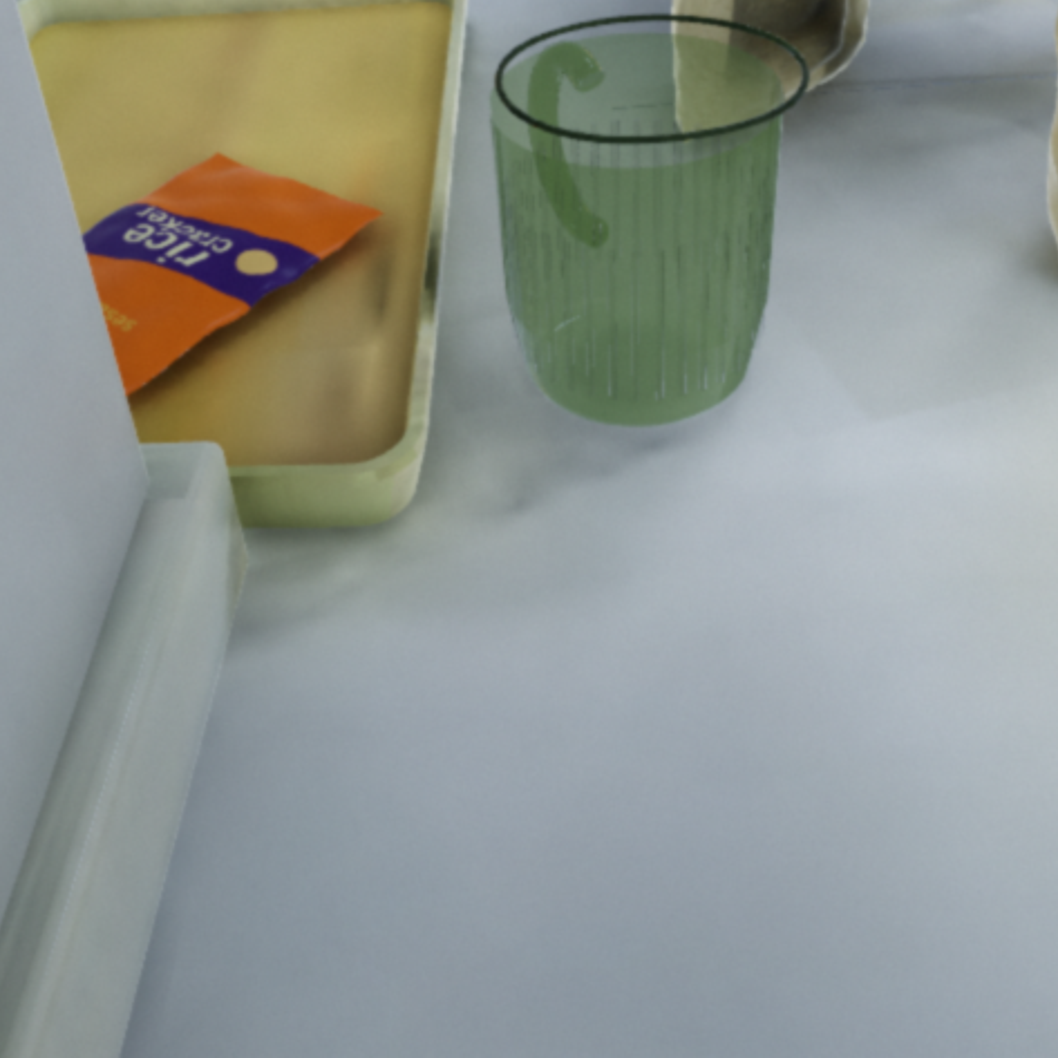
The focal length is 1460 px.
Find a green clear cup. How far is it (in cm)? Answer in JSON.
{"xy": [674, 314], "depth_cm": 39.6}
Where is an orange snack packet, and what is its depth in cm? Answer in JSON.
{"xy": [177, 258], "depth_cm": 48.0}
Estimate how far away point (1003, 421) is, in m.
0.417
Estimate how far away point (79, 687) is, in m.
0.306
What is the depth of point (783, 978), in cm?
28.9
